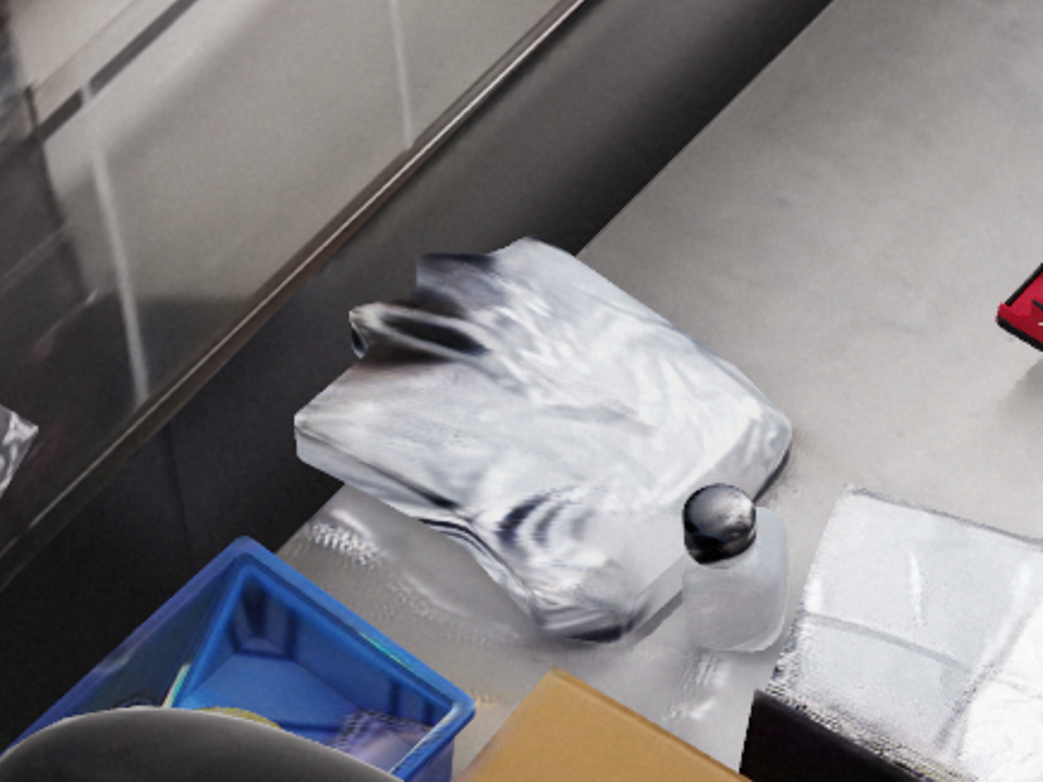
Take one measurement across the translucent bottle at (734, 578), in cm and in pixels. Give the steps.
Physical span: about 6.1 cm
Edge pixels: (682, 578), (788, 578)
Span in pixels = 788 - 682 = 106 px
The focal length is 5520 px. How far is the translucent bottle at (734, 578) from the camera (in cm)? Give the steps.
Depth = focal length * physical span / span in pixels = 5520 * 6.1 / 106 = 317.7 cm
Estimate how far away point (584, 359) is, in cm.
310.2
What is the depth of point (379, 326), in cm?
314.0
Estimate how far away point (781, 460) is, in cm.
310.0
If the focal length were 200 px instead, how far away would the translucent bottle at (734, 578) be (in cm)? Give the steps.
Depth = focal length * physical span / span in pixels = 200 * 6.1 / 106 = 11.5 cm
